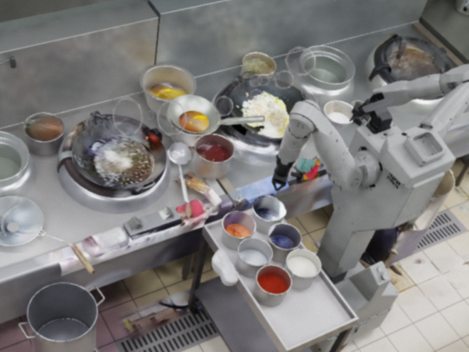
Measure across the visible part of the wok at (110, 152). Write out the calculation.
Real size ≈ 45.1 cm
Opposite edges: (73, 142), (164, 168)
Size in the image = √((164 − 73)² + (168 − 142)²) = 95 px
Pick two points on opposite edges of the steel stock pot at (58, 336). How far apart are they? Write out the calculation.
Real size ≈ 30.9 cm
Opposite edges: (27, 318), (95, 332)
Size in the image = √((95 − 27)² + (332 − 318)²) = 69 px
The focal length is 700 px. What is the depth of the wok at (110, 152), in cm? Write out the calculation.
Depth = focal length × real size ÷ size in the image = 700 × 45.1 ÷ 95 = 332.3 cm
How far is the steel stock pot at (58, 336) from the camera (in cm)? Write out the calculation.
Depth = focal length × real size ÷ size in the image = 700 × 30.9 ÷ 69 = 313.5 cm
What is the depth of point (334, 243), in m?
3.50
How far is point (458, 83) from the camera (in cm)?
324.3
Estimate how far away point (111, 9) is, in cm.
344.7
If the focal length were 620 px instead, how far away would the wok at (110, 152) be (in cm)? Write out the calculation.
Depth = focal length × real size ÷ size in the image = 620 × 45.1 ÷ 95 = 294.3 cm
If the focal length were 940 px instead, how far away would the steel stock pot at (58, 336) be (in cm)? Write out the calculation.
Depth = focal length × real size ÷ size in the image = 940 × 30.9 ÷ 69 = 421.0 cm
